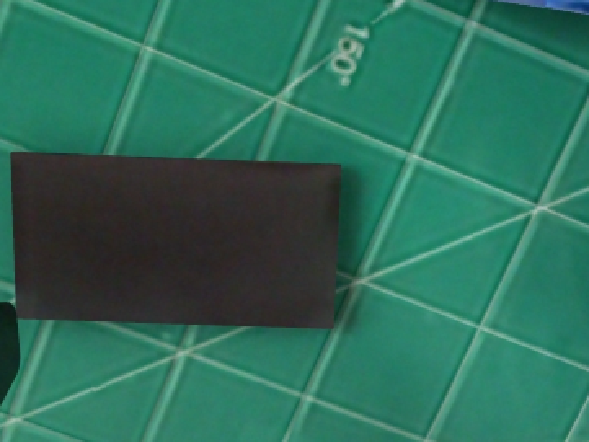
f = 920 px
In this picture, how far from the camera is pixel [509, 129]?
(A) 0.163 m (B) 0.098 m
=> A
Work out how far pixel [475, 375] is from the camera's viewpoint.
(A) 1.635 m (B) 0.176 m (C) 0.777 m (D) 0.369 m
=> B
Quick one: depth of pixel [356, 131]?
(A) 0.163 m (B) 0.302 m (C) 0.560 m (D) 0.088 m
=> A
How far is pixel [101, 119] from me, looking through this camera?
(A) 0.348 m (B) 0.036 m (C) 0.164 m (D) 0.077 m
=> C
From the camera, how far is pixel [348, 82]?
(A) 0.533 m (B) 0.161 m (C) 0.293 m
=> B
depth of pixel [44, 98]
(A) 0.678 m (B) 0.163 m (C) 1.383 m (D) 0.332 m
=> B
